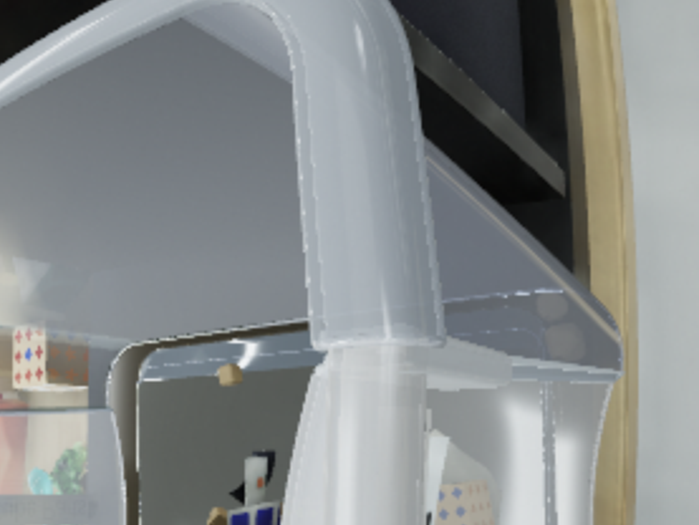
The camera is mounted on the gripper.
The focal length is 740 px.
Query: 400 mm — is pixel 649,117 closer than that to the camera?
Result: No.
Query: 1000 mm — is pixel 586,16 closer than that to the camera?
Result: Yes.
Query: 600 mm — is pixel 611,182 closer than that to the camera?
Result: Yes.
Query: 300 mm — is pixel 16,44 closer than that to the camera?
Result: Yes.
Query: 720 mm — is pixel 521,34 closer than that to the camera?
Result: Yes.
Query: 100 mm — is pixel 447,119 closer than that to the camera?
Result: No.
